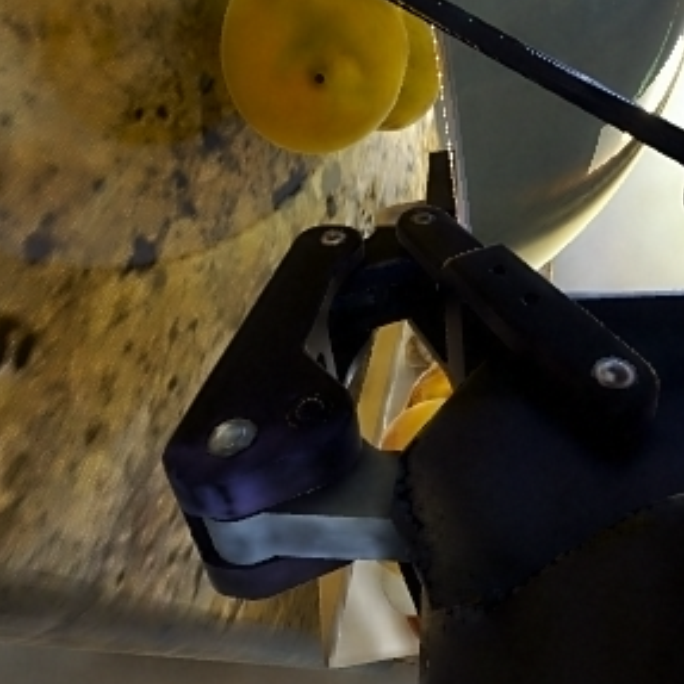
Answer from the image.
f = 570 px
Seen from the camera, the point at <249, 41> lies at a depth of 6.1 inches.
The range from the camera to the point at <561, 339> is 3.0 inches.
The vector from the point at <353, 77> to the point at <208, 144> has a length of 2.3 inches.
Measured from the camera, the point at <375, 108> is 6.5 inches away.
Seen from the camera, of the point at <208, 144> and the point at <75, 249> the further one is the point at <208, 144>.
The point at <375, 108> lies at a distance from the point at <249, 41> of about 1.6 inches.
